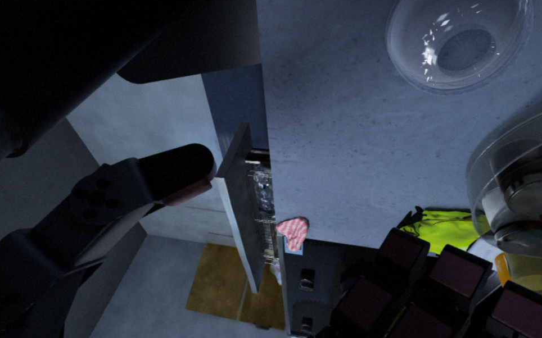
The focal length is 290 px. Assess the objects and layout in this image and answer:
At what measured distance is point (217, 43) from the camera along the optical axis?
0.815 metres

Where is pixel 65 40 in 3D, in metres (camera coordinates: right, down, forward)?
(-0.258, -0.162, 0.370)

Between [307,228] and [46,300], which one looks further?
[307,228]

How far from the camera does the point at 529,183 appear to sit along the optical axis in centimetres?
33.2

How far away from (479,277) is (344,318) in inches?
3.37

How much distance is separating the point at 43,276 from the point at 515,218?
51.7cm

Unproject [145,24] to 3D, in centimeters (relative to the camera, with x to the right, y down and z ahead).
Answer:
(-21.9, -25.3, 51.4)

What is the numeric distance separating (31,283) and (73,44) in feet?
1.259

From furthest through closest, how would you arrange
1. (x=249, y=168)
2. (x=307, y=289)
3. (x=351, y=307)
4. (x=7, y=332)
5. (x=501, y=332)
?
(x=249, y=168) > (x=307, y=289) > (x=351, y=307) > (x=501, y=332) > (x=7, y=332)

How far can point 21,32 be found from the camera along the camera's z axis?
330mm

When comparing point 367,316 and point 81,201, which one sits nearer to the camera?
point 81,201

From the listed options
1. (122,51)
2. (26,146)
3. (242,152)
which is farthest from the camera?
(242,152)

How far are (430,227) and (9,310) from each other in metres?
0.609

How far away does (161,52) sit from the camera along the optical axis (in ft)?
2.864

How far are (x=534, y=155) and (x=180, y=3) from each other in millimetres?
667

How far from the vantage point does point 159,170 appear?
11.9 cm

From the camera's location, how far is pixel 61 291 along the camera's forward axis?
119 millimetres

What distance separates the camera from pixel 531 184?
1.085 feet

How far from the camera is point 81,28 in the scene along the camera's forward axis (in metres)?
0.391

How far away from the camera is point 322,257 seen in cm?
76.6

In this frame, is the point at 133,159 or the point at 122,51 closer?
the point at 133,159

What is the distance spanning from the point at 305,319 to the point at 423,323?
1103 mm

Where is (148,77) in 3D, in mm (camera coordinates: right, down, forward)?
(-395, -295, 950)
